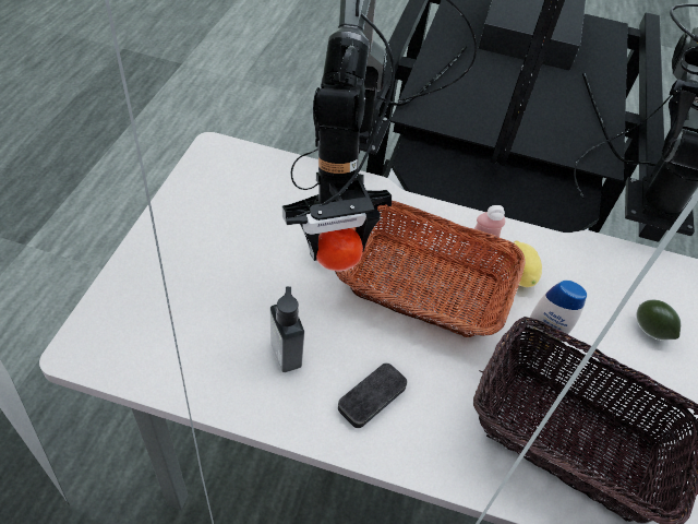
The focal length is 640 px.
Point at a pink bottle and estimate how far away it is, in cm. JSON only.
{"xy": [494, 227], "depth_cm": 111.0}
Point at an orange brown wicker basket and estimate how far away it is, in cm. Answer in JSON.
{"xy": [502, 290], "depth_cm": 109.4}
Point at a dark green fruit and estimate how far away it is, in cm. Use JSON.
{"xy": [665, 328], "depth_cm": 105.1}
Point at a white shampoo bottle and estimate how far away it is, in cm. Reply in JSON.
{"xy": [567, 298], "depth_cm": 92.2}
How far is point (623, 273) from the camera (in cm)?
118.4
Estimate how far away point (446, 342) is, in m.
1.053
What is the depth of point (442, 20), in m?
1.666
